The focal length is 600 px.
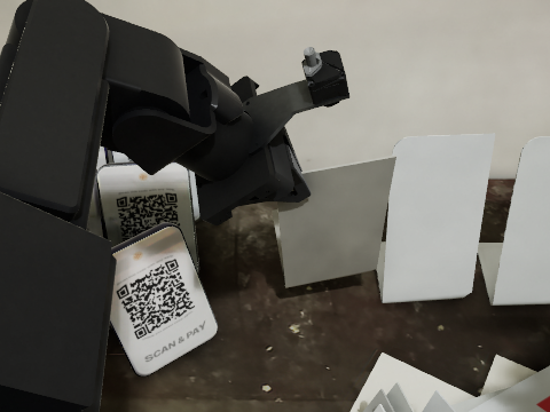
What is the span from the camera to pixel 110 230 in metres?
0.676

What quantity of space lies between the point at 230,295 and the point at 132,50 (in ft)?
1.320

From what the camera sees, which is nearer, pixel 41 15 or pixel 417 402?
pixel 41 15

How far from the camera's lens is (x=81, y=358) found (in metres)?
0.227

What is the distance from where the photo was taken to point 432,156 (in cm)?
61.0

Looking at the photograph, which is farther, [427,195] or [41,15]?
[427,195]

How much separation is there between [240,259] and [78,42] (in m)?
0.451

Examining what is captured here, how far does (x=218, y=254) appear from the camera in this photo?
0.742m

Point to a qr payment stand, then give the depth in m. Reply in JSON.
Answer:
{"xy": [166, 309], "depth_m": 0.619}

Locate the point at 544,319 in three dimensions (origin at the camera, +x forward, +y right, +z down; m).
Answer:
(0.683, 0.302, 0.128)

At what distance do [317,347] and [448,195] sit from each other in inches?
8.51

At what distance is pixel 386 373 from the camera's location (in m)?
0.638

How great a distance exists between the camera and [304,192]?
0.498 metres

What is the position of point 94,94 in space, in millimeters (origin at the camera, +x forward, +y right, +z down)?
(303, -92, -57)

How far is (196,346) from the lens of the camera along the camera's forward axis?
0.653 meters

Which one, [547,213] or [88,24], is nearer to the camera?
[88,24]

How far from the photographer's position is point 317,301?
699 mm

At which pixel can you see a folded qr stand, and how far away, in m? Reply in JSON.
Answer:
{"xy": [338, 247], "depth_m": 0.598}

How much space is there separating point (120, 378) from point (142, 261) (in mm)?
145
